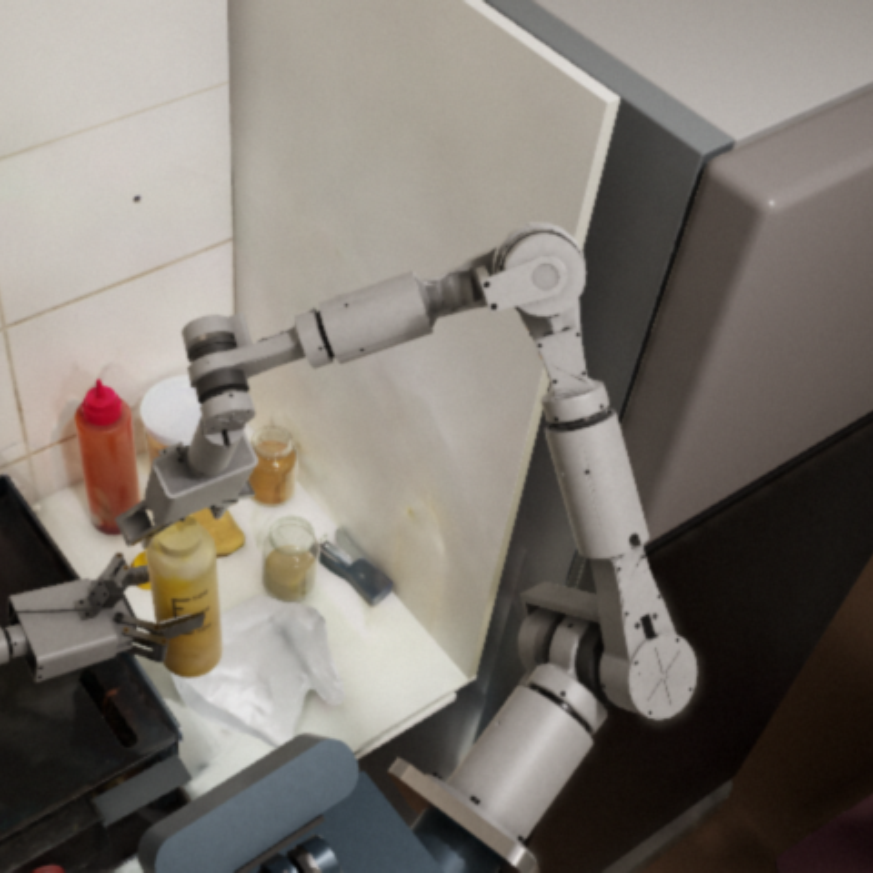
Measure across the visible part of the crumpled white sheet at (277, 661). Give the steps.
Physical size: about 21.1 cm
Opposite edges: (200, 716), (325, 627)
Apparent size = sqrt((325 - 200)^2 + (716 - 627)^2) = 153 px
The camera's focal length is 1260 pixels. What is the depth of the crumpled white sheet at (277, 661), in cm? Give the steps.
Distance = focal length * physical size / apparent size = 1260 * 21.1 / 153 = 173.8 cm
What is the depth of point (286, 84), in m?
1.51
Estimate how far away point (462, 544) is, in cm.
162.4
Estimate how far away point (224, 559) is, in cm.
190.5
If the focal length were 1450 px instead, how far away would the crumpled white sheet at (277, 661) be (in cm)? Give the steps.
Distance = focal length * physical size / apparent size = 1450 * 21.1 / 153 = 200.0 cm
